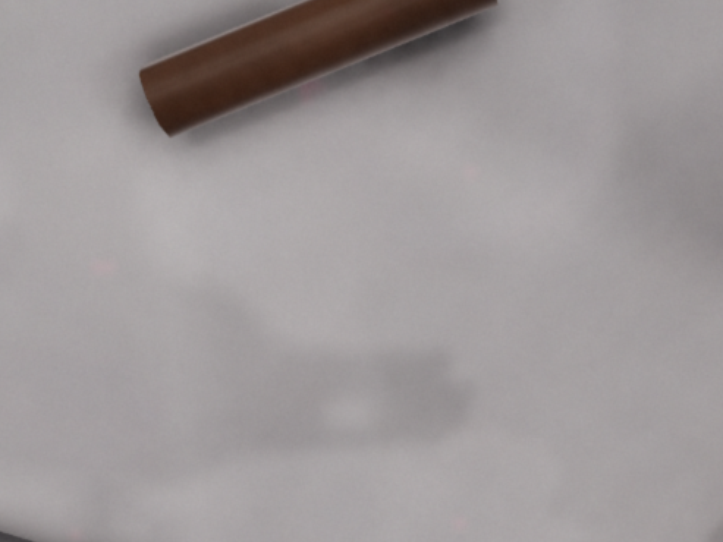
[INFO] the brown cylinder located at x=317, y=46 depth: 29.0 cm
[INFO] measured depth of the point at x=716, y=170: 33.1 cm
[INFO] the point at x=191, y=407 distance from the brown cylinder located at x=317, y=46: 11.1 cm
